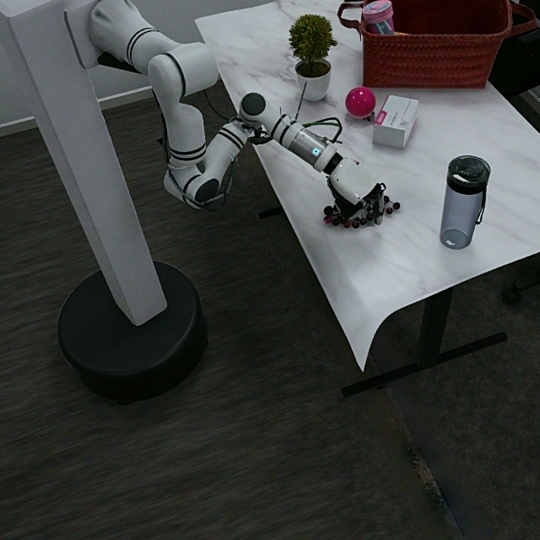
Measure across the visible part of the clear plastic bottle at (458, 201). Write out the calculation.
Actual size ~ 8.0 cm
Edges: (443, 199), (484, 206)
Size in the image = sqrt((484 - 443)**2 + (206 - 199)**2) = 42 px
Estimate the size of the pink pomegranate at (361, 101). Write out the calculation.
Actual size ~ 7.6 cm
Edges: (356, 117), (366, 87)
Size in the image = sqrt((366 - 356)**2 + (117 - 87)**2) = 32 px
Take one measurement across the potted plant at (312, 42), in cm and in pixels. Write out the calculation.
Actual size ~ 22.4 cm
Edges: (307, 14), (323, 96)
Size in the image = sqrt((323 - 307)**2 + (96 - 14)**2) = 84 px
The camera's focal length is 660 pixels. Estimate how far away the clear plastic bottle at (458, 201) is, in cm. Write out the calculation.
Depth = focal length * actual size / size in the image = 660 * 8.0 / 42 = 125.7 cm
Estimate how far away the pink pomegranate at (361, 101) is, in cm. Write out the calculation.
Depth = focal length * actual size / size in the image = 660 * 7.6 / 32 = 156.8 cm
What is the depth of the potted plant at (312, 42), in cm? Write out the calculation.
Depth = focal length * actual size / size in the image = 660 * 22.4 / 84 = 176.0 cm
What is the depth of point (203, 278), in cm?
235.1
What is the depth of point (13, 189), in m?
2.736
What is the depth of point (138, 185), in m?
2.690
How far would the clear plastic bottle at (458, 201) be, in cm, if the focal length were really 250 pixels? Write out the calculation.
Depth = focal length * actual size / size in the image = 250 * 8.0 / 42 = 47.6 cm
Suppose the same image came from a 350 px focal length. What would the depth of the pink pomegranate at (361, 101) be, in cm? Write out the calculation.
Depth = focal length * actual size / size in the image = 350 * 7.6 / 32 = 83.1 cm
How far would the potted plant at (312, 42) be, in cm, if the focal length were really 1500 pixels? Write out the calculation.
Depth = focal length * actual size / size in the image = 1500 * 22.4 / 84 = 400.0 cm
